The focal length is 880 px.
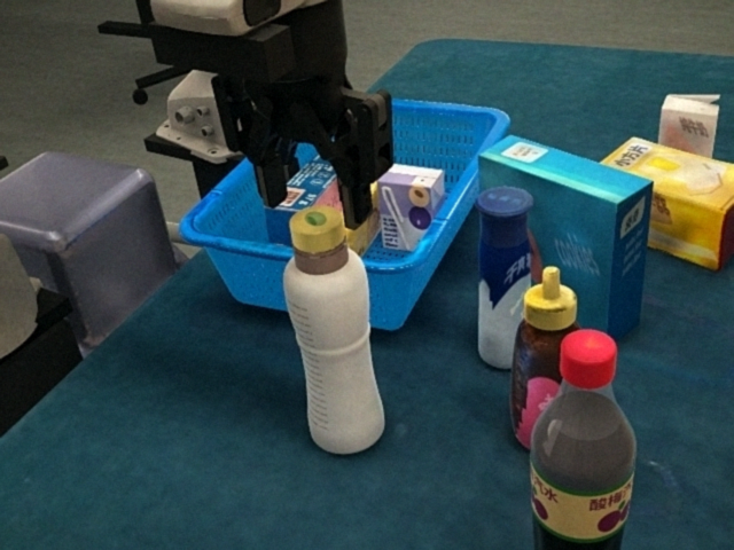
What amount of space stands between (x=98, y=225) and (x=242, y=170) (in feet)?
0.81

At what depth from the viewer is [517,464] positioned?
738mm

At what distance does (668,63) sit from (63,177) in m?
0.92

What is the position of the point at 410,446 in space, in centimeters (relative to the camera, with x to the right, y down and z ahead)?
(3.7, 14.9, 76.6)

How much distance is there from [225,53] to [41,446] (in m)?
0.47

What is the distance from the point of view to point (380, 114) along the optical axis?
574 mm

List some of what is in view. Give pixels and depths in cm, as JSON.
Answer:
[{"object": "soda bottle", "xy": [577, 421], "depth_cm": 50.1}, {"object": "white drink bottle", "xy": [326, 297], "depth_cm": 66.5}]

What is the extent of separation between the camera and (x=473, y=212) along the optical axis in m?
1.07

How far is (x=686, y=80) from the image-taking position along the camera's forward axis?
51.74 inches

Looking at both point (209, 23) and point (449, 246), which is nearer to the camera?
point (209, 23)

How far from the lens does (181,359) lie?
0.90 metres

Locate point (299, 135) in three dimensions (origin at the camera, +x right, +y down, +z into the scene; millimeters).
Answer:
(-46, -97, 613)

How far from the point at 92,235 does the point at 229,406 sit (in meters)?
0.40

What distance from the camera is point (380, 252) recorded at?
100.8 cm

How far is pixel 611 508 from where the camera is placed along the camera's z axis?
0.53 meters

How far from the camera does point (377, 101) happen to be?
570mm

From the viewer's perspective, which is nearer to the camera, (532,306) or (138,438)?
(532,306)

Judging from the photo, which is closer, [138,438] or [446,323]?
[138,438]
